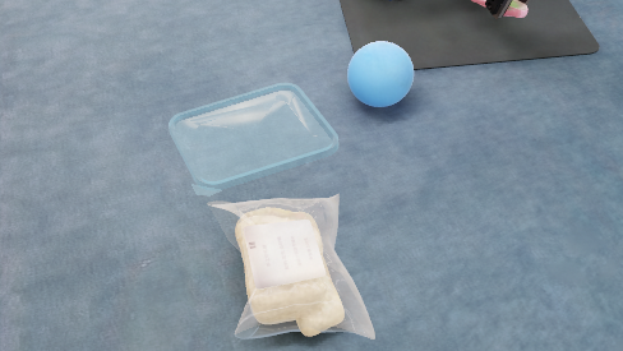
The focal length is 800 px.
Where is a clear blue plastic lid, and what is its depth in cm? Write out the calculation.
Location: (285, 141)
Edges: (182, 158), (320, 112)
Size in the image = √((320 − 182)² + (158 − 112)²) = 145 px
True size ≈ 14.3 cm
Distance = focal length × true size ÷ size in the image = 800 × 14.3 ÷ 145 = 78.9 cm
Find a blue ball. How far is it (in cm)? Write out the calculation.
Location: (372, 74)
Edges: (347, 74), (413, 74)
Size in the image = 413 − 347 = 66 px
True size ≈ 6.1 cm
Distance = focal length × true size ÷ size in the image = 800 × 6.1 ÷ 66 = 73.9 cm
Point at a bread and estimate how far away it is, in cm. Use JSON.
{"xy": [307, 262], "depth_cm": 58.7}
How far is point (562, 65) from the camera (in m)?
0.806
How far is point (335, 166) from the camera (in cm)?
72.7
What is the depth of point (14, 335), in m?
0.619
